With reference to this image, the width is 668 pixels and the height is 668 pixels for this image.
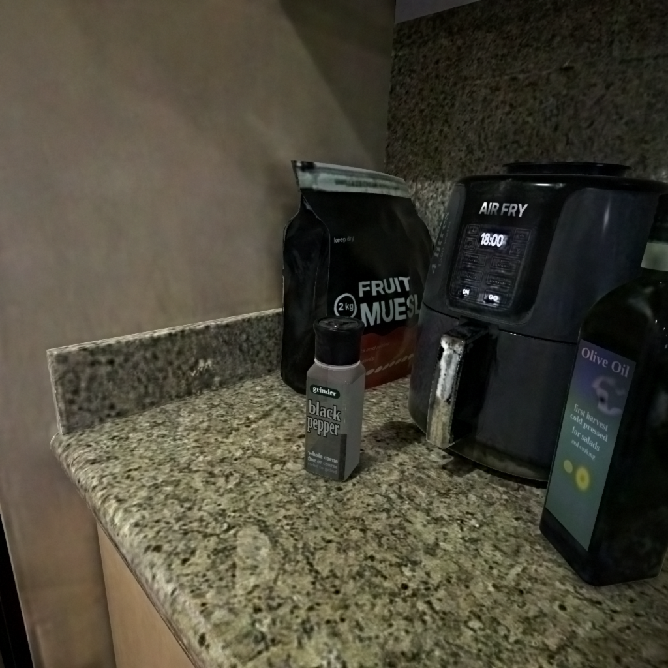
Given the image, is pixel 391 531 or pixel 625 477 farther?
pixel 391 531

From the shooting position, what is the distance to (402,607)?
34.1 centimetres

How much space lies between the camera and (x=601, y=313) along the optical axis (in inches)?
13.64

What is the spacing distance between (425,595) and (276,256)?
0.535m

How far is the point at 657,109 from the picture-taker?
558 millimetres

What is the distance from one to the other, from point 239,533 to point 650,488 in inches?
13.30

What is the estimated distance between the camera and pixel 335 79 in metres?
0.736

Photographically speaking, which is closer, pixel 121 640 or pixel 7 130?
pixel 7 130

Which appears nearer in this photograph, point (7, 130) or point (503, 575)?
point (503, 575)

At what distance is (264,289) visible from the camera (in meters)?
0.737

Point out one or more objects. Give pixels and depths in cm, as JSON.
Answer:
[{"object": "small spice jar", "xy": [340, 343], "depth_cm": 44.4}]

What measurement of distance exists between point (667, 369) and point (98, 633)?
2.647ft

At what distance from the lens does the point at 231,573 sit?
0.365 m

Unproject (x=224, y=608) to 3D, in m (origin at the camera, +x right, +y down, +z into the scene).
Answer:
(-0.082, 0.204, 0.334)

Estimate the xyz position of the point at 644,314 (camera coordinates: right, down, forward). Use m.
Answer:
(0.216, -0.013, 0.314)

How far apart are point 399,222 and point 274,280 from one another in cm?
22.6

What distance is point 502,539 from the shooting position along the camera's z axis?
41.5 centimetres

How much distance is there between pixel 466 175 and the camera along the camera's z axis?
0.750 metres
